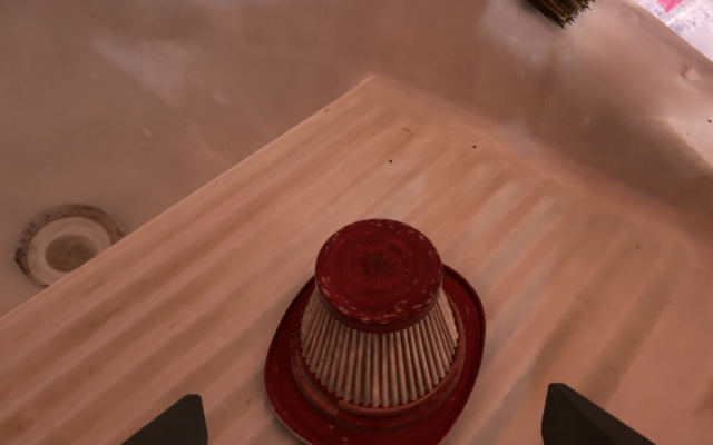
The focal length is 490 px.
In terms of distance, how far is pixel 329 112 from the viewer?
1.150 ft

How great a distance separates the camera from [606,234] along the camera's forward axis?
0.892ft

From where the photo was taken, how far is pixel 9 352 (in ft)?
0.777

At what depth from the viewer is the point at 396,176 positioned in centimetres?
30.9

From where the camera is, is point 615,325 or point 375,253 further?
point 615,325

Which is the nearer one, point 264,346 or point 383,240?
point 383,240

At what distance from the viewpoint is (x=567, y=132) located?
12.44 inches

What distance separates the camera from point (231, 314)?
0.811 ft

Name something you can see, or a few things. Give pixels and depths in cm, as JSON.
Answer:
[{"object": "red cone filter", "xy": [371, 303], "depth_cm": 17.0}]

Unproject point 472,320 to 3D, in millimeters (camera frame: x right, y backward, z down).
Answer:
(55, -232, 47)

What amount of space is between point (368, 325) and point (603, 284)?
0.149 m

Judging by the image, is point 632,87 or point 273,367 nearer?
point 273,367

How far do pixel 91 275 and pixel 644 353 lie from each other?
0.279m

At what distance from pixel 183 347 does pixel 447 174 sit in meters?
0.182

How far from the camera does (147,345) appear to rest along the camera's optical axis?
23.6cm

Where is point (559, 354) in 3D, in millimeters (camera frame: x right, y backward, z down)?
(94, -228, 61)

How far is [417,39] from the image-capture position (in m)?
0.356

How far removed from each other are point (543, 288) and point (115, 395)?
0.694 feet
